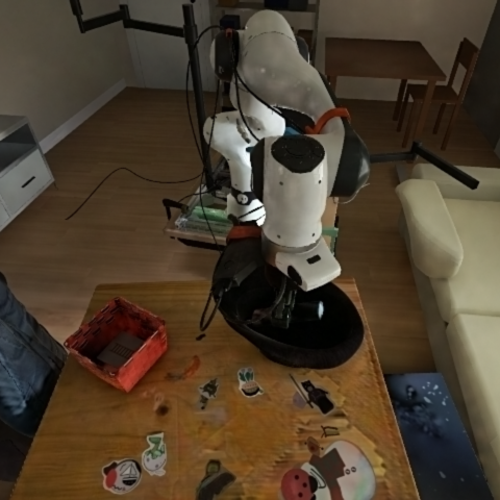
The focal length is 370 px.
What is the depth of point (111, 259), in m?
2.301
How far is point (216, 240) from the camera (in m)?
1.355
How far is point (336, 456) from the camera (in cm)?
60.2
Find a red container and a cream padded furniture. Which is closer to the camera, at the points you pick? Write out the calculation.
Red container: at (110, 315), depth ≈ 74.1 cm
Cream padded furniture: at (443, 252), depth ≈ 166.9 cm
Compare the depths: 74.1 < 166.9
Closer: red container
